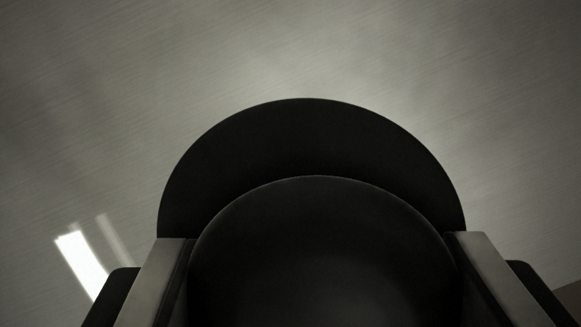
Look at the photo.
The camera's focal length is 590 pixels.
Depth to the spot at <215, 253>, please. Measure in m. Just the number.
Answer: 0.087
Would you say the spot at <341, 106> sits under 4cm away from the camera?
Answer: No
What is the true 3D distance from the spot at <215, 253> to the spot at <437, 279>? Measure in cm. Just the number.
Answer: 3.3
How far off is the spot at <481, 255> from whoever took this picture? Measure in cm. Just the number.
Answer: 9.4
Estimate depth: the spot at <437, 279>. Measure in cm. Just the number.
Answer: 8.7
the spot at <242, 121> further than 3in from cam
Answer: Yes
